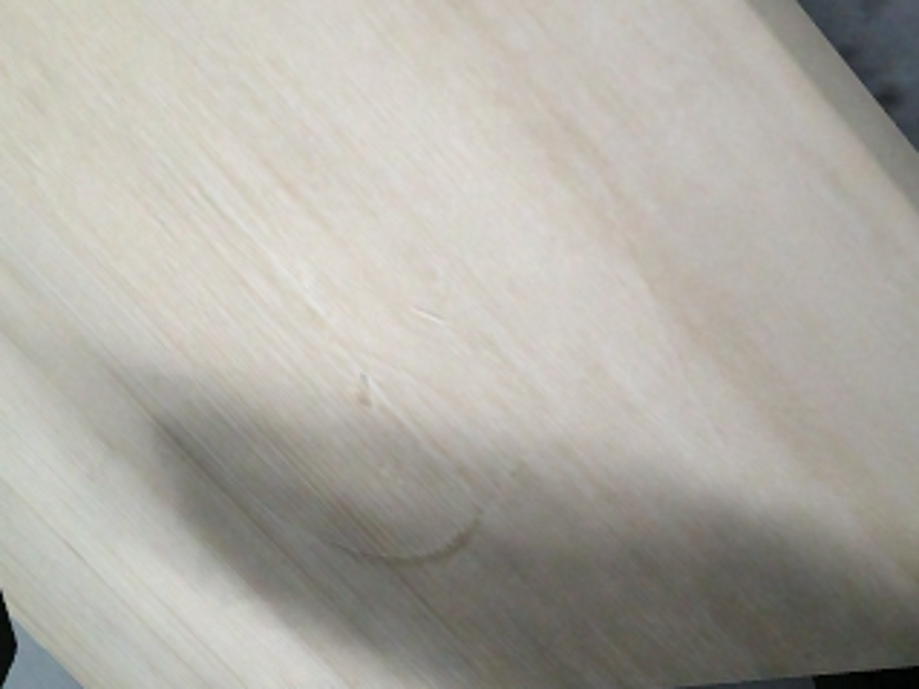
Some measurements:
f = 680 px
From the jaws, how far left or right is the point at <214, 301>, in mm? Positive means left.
+23
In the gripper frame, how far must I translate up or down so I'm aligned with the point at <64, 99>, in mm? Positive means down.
-58
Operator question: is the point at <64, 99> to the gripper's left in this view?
Yes.
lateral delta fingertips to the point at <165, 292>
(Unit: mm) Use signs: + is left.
+31
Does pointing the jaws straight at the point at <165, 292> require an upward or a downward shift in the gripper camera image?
up
